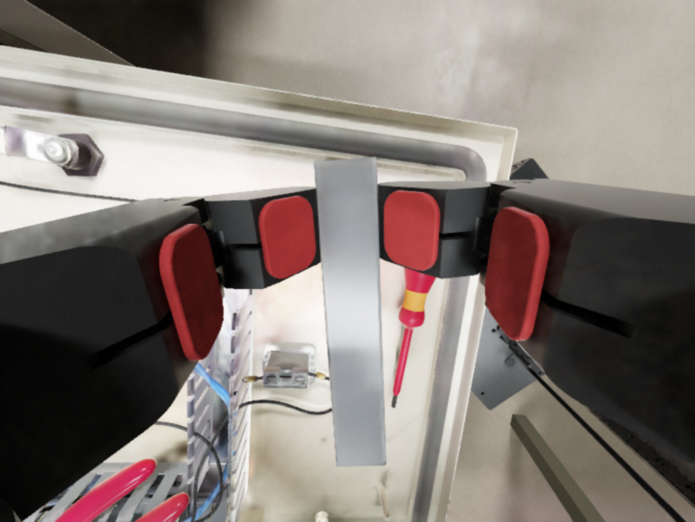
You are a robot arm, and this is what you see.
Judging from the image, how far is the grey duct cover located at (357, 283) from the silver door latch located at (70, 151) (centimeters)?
19.1 centimeters
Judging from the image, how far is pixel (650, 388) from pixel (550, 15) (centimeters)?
144.9 centimeters
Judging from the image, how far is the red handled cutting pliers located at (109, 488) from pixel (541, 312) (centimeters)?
24.3 centimeters
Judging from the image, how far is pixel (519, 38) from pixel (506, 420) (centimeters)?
155.4 centimeters
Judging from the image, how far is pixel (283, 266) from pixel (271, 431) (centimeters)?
18.4 centimeters
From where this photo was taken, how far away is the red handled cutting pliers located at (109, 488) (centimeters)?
16.5 centimeters
